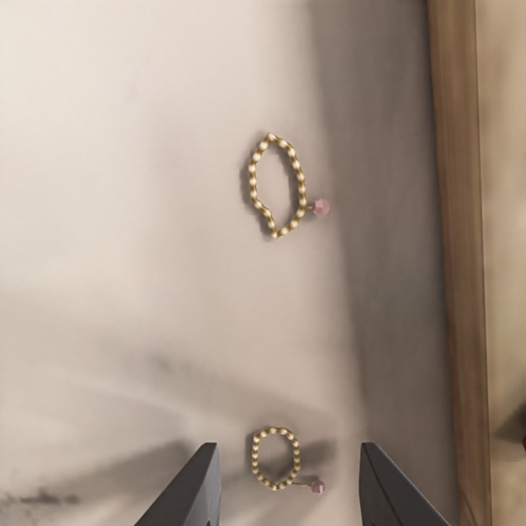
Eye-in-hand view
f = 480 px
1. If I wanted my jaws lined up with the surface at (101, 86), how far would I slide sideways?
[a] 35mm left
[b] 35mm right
[a] 35mm left
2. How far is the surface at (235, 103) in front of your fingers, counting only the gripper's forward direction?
10mm
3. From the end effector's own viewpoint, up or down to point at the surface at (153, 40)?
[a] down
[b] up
[b] up
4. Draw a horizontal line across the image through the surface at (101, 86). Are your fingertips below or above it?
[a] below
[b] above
[a] below
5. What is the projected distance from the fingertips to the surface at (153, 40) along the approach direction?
10mm
